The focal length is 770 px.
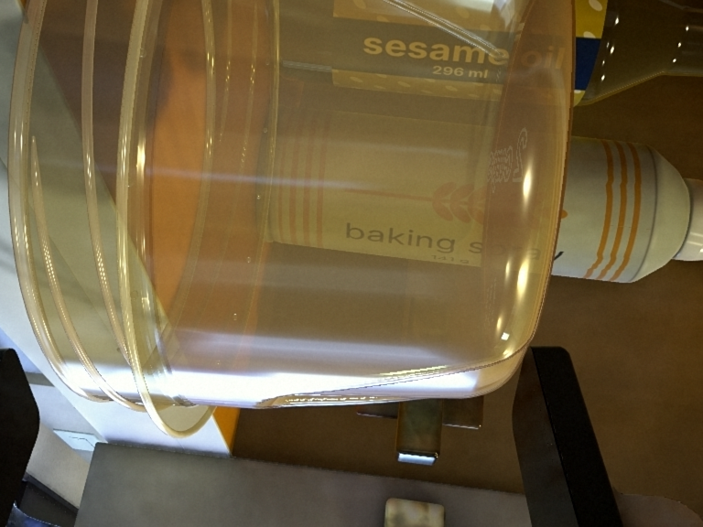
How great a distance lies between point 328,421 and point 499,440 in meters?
0.069

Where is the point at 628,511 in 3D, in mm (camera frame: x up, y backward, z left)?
(-34, -108, -38)

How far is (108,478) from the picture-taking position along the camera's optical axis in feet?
0.961

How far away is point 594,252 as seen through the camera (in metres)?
0.292

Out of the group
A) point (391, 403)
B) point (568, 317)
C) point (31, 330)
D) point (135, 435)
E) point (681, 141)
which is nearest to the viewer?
point (31, 330)

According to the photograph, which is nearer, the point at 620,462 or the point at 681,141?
the point at 620,462

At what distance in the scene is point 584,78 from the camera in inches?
11.11

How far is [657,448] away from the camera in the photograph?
31.0 centimetres

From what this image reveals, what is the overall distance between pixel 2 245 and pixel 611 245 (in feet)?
0.695

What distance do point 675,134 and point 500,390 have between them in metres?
0.167

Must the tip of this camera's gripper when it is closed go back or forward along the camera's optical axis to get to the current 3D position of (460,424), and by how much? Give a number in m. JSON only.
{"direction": "forward", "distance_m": 0.166}

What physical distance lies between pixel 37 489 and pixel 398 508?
1283mm

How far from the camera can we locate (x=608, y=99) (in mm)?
397

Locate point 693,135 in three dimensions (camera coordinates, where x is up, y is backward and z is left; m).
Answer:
(0.063, -0.386, -0.169)

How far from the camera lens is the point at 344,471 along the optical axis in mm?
304

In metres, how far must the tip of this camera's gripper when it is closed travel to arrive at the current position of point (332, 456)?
0.174

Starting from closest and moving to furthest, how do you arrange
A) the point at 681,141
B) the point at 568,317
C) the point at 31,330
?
1. the point at 31,330
2. the point at 568,317
3. the point at 681,141

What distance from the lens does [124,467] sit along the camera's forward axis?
11.59 inches

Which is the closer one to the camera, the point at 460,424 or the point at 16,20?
the point at 16,20

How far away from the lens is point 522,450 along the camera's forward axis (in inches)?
5.27

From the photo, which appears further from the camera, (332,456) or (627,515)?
(332,456)

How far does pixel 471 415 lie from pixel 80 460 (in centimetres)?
149.6

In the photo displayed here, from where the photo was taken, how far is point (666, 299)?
0.342m

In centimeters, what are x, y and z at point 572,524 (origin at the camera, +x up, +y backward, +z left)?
(-3.5, -10.6, -3.0)

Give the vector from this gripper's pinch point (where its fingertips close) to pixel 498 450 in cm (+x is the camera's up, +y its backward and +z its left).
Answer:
(-6.2, -16.4, -7.2)

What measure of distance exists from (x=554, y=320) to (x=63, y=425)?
127.5 cm

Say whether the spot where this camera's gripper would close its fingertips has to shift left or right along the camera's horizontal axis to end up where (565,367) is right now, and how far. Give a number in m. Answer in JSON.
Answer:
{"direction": "right", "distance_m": 0.048}
